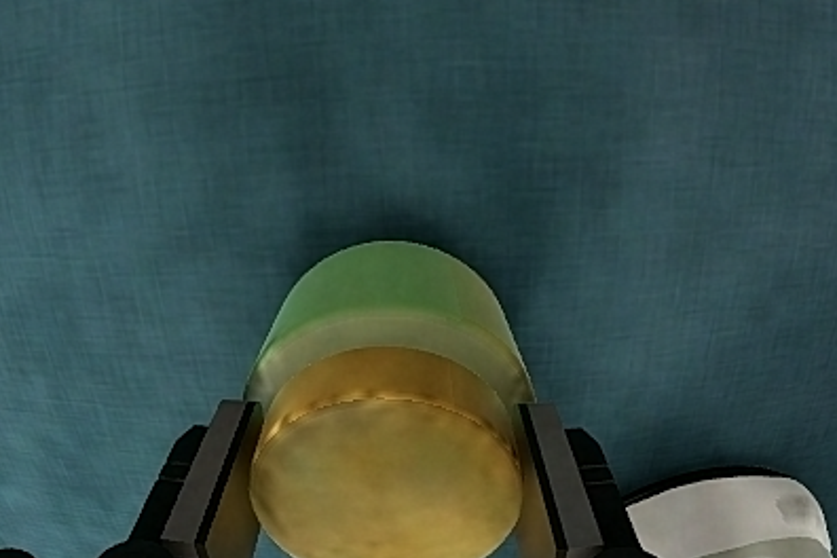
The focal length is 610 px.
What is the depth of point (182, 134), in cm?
13.6
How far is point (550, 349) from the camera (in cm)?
15.5
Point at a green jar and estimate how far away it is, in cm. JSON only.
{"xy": [311, 326], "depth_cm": 10.3}
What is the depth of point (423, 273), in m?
0.118
